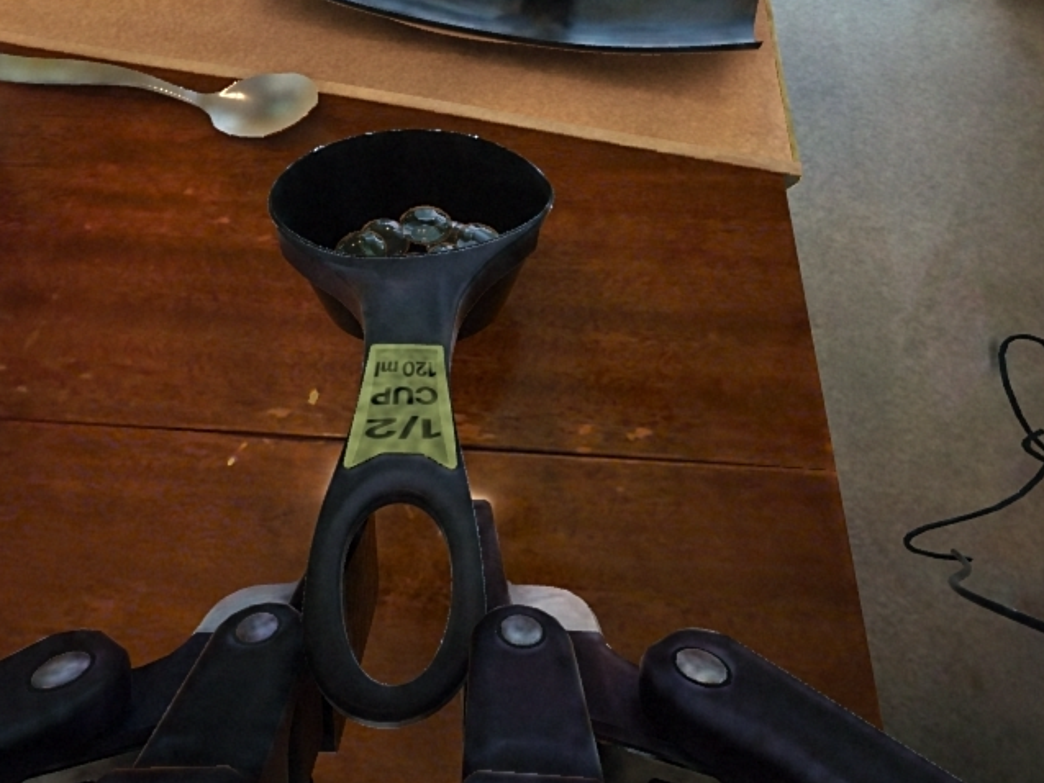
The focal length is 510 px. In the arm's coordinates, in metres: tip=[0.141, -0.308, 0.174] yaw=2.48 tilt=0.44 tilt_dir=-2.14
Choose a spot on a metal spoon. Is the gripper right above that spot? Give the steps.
Metal spoon: at (279, 107)
Spot straight below the gripper: (446, 529)
Error right in the image ≈ -0.085 m
Error up in the image ≈ 0.197 m
Image right, in the arm's axes = (cos(yaw), sin(yaw)) = (cos(2.48), sin(2.48)) = (-0.789, 0.614)
Image up, in the arm's axes = (-sin(yaw), cos(yaw)) = (-0.614, -0.789)
Move = error right * image right + error up * image up = -0.085 * (-0.789, 0.614) + 0.197 * (-0.614, -0.789) = (-0.054, -0.208) m
Goal = tip + move = (0.141, -0.308) + (-0.054, -0.208) = (0.087, -0.516) m
Distance to move = sqrt((-0.054)^2 + (-0.208)^2) = 0.215 m
Lined up (within 0.02 m)? 0.215 >= 0.02, so no
